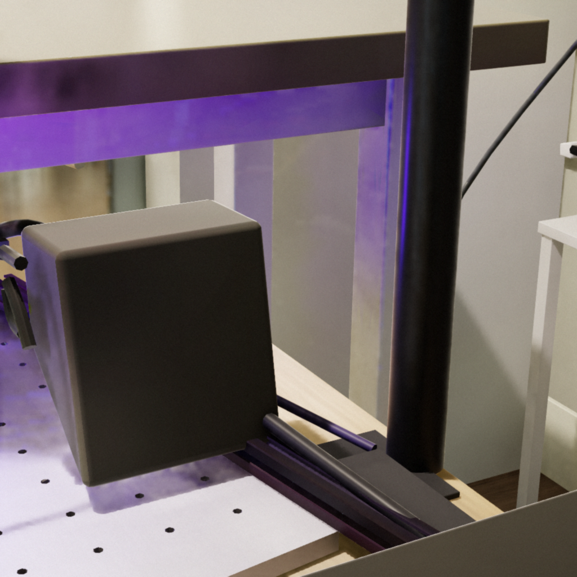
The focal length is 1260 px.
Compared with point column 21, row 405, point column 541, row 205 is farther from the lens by 1.29 meters.
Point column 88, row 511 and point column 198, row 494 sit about 0.06 meters from each other.
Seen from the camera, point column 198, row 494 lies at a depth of 0.70 meters.
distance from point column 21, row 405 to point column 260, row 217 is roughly 0.91 meters
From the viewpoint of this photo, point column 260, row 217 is 1.68 meters away.
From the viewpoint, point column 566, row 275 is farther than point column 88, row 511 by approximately 1.45 meters.
